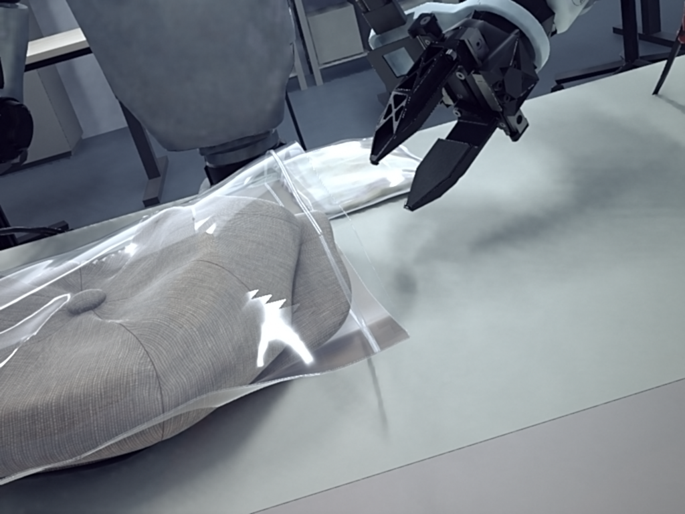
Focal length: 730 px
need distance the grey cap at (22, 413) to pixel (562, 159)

15 inches

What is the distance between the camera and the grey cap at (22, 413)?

11 inches

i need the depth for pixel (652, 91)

23 inches

